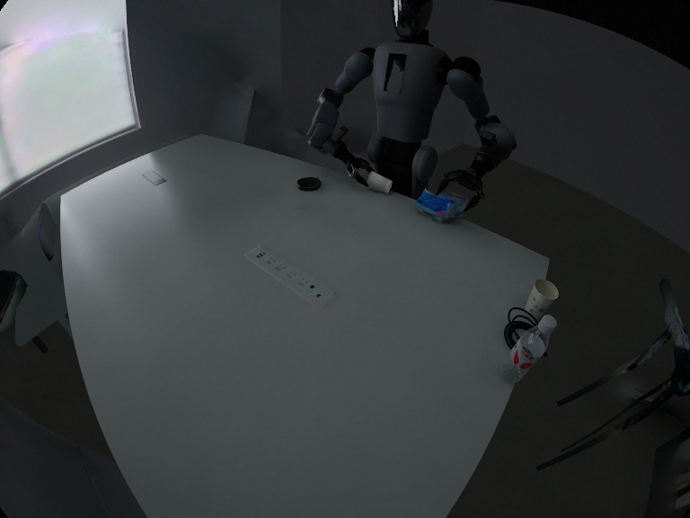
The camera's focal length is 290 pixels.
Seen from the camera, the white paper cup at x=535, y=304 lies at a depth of 61.2cm.
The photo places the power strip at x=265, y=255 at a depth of 80.2cm.
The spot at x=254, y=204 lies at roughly 103.7cm from the camera.
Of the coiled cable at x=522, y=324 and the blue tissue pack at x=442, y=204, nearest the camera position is the coiled cable.
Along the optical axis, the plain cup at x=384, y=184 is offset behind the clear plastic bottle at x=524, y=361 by 64.2cm.
